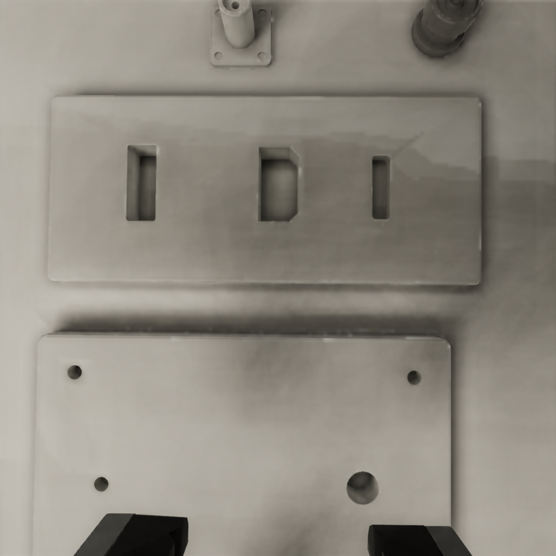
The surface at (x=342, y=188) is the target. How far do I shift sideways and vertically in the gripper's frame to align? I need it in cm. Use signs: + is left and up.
-1.7, 7.8
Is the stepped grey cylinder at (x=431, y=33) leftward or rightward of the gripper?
right
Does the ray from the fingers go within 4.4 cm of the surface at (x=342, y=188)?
No
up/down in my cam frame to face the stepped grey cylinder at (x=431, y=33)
up
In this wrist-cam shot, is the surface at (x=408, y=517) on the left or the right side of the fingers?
right
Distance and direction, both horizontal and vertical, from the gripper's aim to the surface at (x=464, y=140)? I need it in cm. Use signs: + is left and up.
-5.0, 9.0
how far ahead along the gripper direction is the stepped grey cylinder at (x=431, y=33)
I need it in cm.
3.2
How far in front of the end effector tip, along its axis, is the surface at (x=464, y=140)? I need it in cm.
3.1
